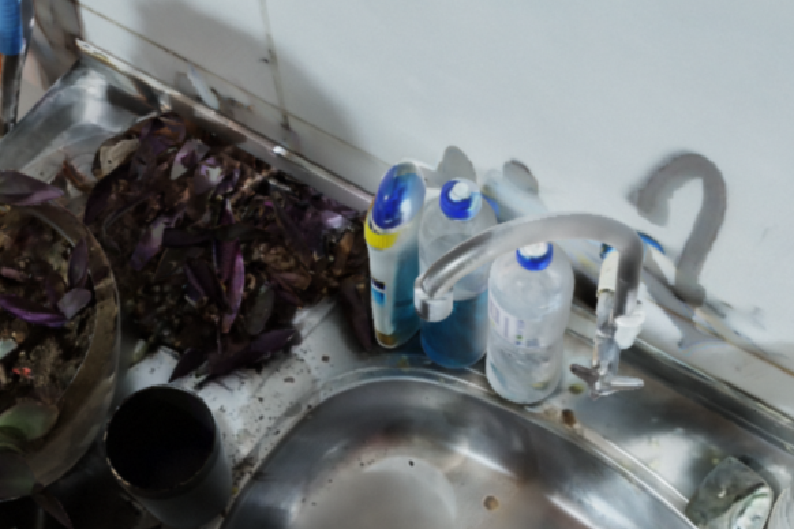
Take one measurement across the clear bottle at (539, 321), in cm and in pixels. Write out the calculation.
Physical size ≈ 6.0 cm
Opposite edges: (490, 320), (567, 323)
Size in the image = √((567 − 490)² + (323 − 320)²) = 77 px
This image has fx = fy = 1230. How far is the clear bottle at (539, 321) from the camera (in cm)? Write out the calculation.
Distance from the camera = focal length × physical size / size in the image = 1230 × 6.0 / 77 = 95.8 cm
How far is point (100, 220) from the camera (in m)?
1.129
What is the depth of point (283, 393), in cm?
108.3
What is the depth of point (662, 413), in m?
1.062
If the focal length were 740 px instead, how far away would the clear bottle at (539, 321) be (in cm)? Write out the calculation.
Distance from the camera = focal length × physical size / size in the image = 740 × 6.0 / 77 = 57.7 cm
